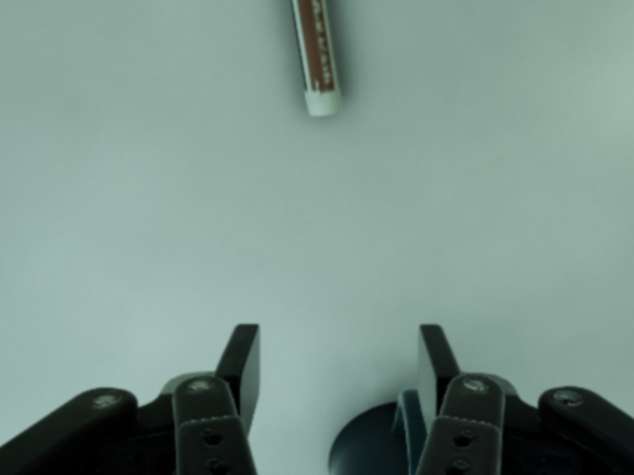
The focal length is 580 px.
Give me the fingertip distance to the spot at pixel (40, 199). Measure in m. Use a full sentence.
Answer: From the end effector fingertips to the spot at pixel (40, 199) it is 0.229 metres.
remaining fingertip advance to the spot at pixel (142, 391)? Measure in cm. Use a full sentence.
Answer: The along-axis distance from the fingertips to the spot at pixel (142, 391) works out to 18.3 centimetres.
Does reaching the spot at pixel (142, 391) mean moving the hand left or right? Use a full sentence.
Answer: The spot at pixel (142, 391) is positioned to the gripper's left.
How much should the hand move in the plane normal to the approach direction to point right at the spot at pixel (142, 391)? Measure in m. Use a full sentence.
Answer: The in-plane displacement from the gripper axis to the spot at pixel (142, 391) amounts to 0.124 metres to the left and 0.107 metres down.
